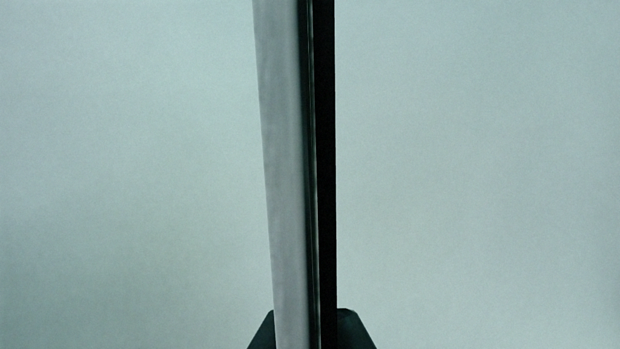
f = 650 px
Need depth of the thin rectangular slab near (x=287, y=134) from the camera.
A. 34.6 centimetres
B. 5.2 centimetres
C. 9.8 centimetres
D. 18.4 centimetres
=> B.
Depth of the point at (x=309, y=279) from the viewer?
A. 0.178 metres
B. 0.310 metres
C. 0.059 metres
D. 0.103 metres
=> C.
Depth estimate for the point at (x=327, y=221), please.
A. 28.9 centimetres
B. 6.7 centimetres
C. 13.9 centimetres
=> B.
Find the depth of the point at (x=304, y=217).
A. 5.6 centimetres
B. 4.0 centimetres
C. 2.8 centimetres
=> A.
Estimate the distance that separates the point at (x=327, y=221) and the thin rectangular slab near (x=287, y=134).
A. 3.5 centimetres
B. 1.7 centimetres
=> B.
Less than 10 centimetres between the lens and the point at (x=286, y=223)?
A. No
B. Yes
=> B.
